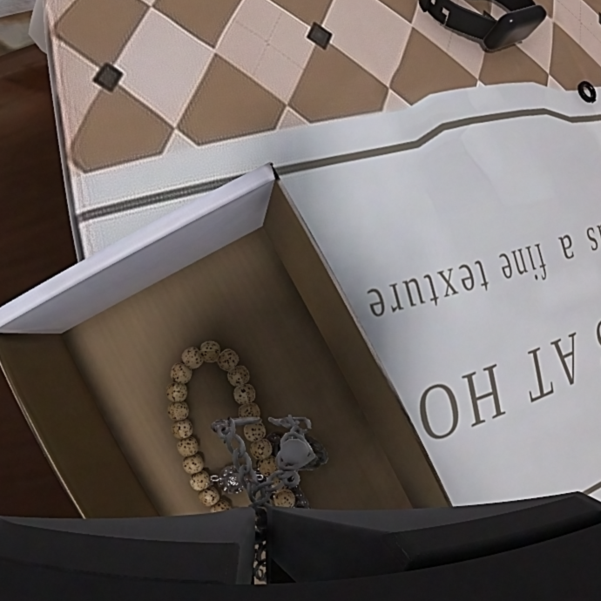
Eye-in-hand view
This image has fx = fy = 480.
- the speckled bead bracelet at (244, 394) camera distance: 21.1 cm
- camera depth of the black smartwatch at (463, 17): 23.5 cm
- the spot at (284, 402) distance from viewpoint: 22.5 cm
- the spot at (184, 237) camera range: 16.9 cm
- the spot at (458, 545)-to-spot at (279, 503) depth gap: 18.0 cm
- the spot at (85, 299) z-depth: 17.5 cm
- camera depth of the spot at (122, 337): 21.6 cm
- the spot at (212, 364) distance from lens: 22.1 cm
